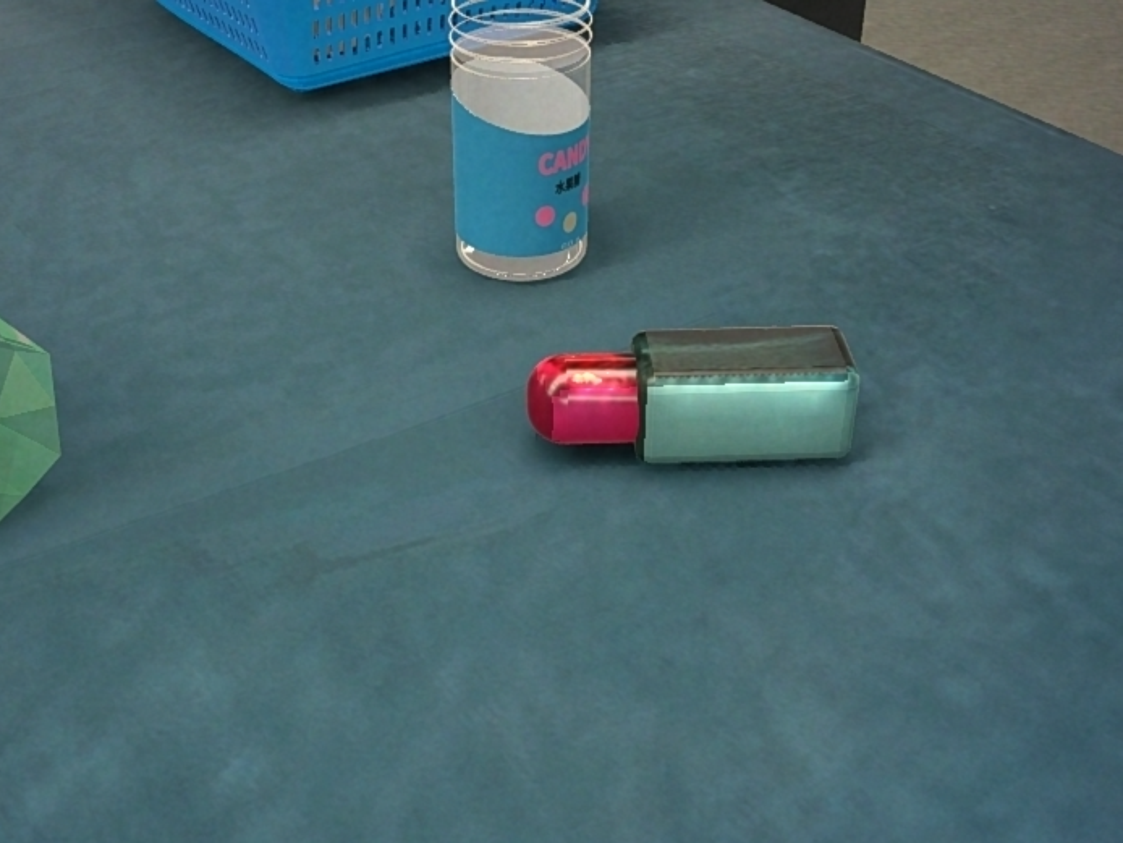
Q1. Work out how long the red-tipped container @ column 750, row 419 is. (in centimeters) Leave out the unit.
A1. 7.3

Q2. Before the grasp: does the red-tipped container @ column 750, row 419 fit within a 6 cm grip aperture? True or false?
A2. true

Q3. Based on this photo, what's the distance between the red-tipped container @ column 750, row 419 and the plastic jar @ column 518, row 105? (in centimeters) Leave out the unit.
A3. 16.0

